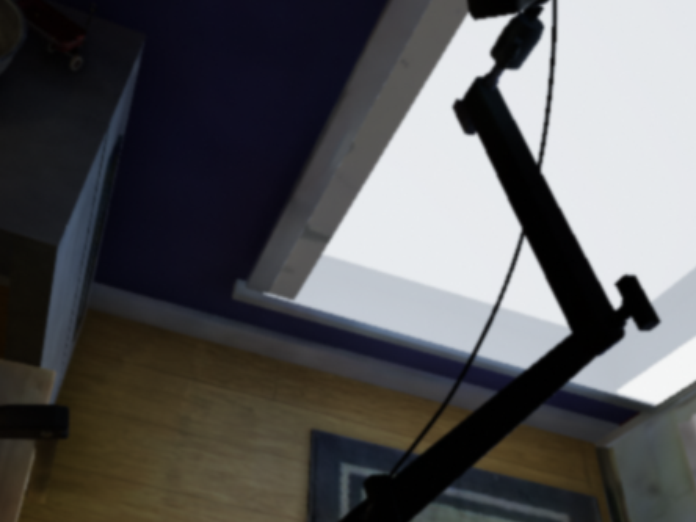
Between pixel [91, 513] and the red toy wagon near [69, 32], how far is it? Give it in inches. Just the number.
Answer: 34.9
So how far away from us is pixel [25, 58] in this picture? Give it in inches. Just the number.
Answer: 36.7
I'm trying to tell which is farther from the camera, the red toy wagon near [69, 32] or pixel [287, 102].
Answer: pixel [287, 102]
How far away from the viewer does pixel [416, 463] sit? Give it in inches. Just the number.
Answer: 14.6
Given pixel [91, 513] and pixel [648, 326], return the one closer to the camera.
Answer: pixel [648, 326]
